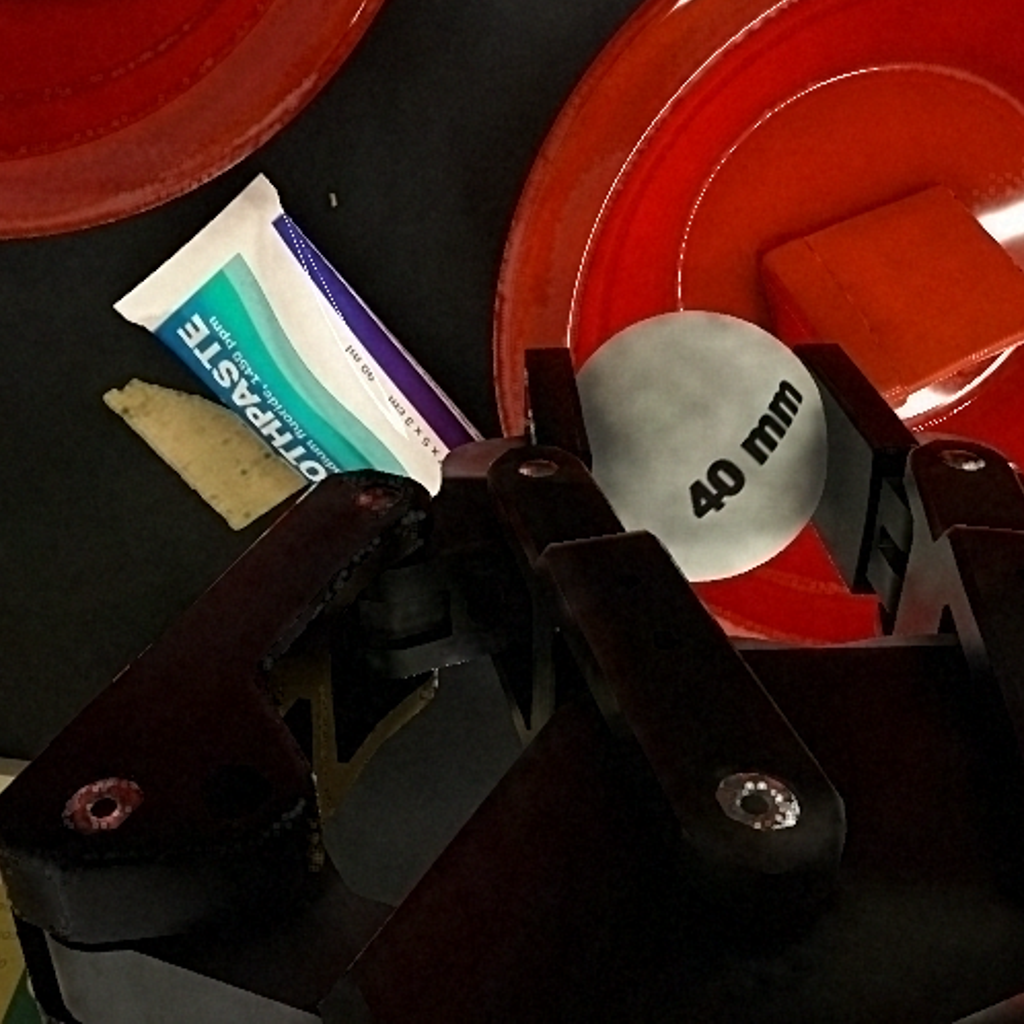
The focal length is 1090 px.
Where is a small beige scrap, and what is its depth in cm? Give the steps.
Location: (173, 418)
Edges: (139, 380), (273, 507)
Size in pixels = √((273 − 139)² + (507 − 380)²) = 185 px
True size ≈ 4.6 cm
Distance = focal length × true size / size in pixels = 1090 × 4.6 / 185 = 27.1 cm
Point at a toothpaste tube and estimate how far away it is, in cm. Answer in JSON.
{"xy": [307, 383], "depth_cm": 23.9}
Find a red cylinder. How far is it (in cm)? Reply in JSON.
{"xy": [887, 301], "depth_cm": 23.1}
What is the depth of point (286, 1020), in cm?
7.6
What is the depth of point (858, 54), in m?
0.23
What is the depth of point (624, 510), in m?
0.15
